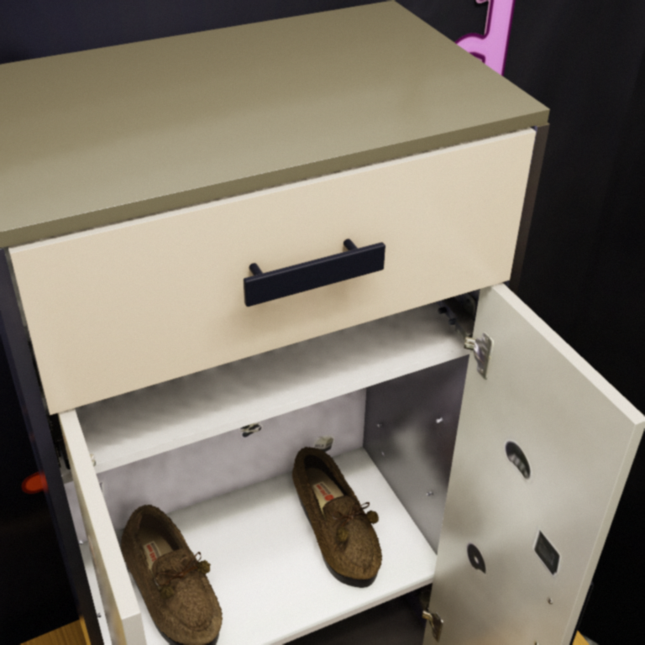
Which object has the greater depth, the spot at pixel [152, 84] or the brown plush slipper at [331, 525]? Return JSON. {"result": "brown plush slipper at [331, 525]"}
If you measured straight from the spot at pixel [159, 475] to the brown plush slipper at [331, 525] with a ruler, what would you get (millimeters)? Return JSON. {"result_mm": 272}
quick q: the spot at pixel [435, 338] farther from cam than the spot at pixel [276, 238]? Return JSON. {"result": true}
